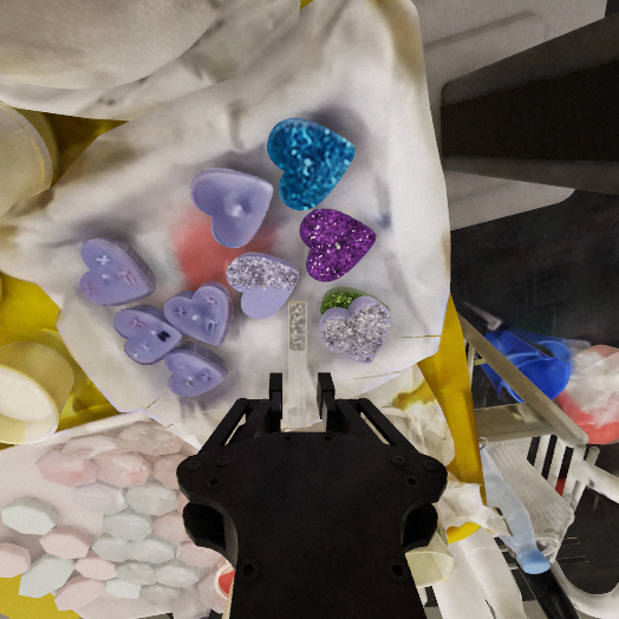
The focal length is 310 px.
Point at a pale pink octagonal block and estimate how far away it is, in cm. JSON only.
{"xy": [67, 546], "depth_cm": 30.9}
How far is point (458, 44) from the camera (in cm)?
58.9
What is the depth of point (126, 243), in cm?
16.5
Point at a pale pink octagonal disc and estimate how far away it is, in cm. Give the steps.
Pixel: (62, 462)
Edges: (40, 458), (96, 479)
Apparent size = √((96 - 40)² + (479 - 458)²) = 60 px
Physical size ≈ 4.6 cm
Distance from the camera = focal length × physical size / apparent size = 310 × 4.6 / 60 = 23.8 cm
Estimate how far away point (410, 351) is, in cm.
17.9
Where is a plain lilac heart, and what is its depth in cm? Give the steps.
Pixel: (214, 195)
Edges: (190, 194), (263, 218)
Apparent size = √((263 - 190)² + (218 - 194)²) = 77 px
Physical size ≈ 3.5 cm
Distance from the camera = focal length × physical size / apparent size = 310 × 3.5 / 77 = 14.1 cm
